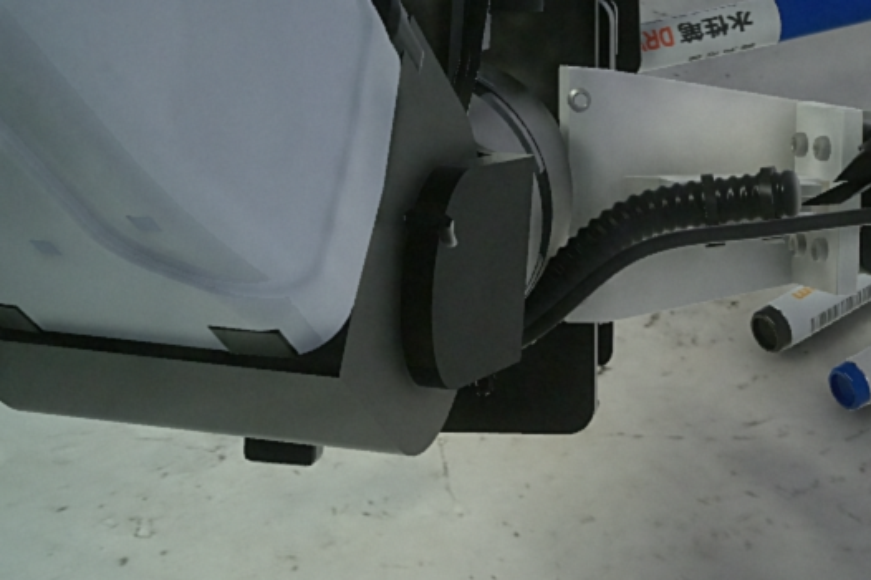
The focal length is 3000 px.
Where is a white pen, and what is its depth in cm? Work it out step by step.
Position in the image: (760, 24)
Edge pixels: (701, 10), (711, 57)
Span in pixels = √((711 - 701)² + (57 - 10)²) = 48 px
Actual span ≈ 1.3 cm
Distance = focal length · actual span / span in pixels = 3000 · 1.3 / 48 = 81.2 cm
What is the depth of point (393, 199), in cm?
44.6
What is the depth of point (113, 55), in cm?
35.7
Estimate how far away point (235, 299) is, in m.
0.411
